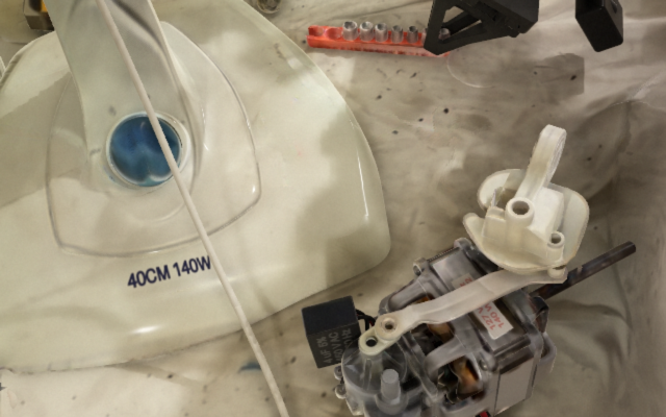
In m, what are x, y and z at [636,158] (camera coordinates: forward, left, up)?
(0.584, -0.220, 0.036)

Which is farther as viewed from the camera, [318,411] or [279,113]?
[279,113]

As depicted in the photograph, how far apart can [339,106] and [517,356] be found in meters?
0.248

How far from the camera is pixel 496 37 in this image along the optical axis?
2.021ft

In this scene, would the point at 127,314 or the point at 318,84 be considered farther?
the point at 318,84

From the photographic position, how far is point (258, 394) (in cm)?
50.7

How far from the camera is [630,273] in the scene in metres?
0.530

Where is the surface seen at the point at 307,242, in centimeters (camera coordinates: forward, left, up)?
(54.3, 1.7, -2.3)

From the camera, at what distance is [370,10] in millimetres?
711

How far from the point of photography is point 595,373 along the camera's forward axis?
0.492 meters

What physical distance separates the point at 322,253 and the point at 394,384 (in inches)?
5.73

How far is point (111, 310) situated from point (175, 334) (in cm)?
4.4

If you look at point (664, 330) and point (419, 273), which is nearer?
point (419, 273)

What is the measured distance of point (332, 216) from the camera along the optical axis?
55.5 cm

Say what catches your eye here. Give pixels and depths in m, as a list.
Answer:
- red socket rail [314, 39]: 0.682 m
- grey fan motor [485, 288]: 0.420 m
- white cord [227, 286]: 0.492 m

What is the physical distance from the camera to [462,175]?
592 millimetres

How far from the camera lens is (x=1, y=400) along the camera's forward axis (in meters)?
0.516

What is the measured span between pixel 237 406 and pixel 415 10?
0.378 meters
